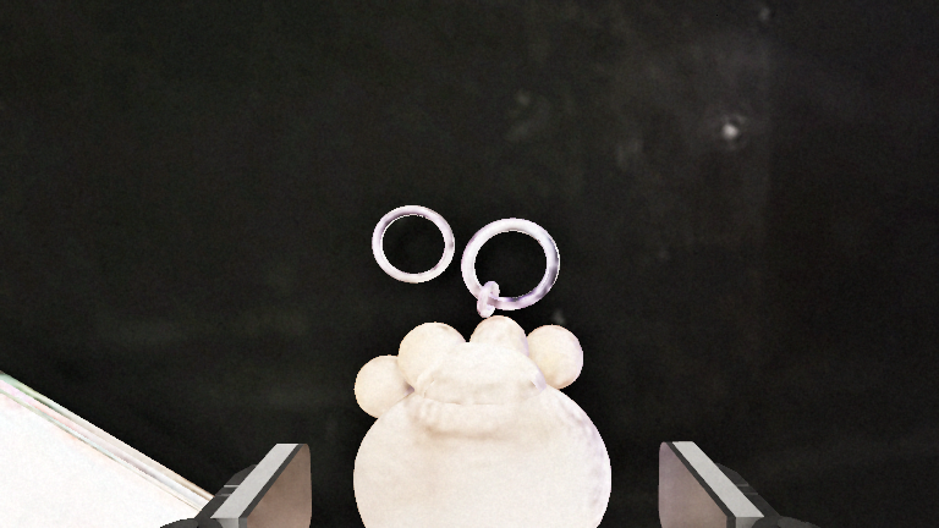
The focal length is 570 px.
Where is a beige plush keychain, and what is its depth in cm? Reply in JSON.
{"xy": [495, 428], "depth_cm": 13.7}
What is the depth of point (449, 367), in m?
0.14
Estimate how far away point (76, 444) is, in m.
0.17
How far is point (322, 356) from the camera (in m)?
0.18
